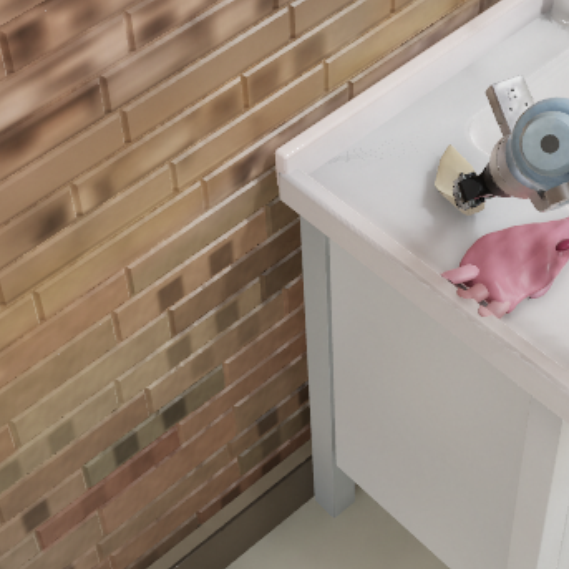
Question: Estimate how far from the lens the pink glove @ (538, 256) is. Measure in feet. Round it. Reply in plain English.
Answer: That's 6 ft.

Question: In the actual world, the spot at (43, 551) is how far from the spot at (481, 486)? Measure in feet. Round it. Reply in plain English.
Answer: Close to 2 ft.

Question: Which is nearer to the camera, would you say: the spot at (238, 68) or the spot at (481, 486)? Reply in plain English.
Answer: The spot at (238, 68) is the nearer one.

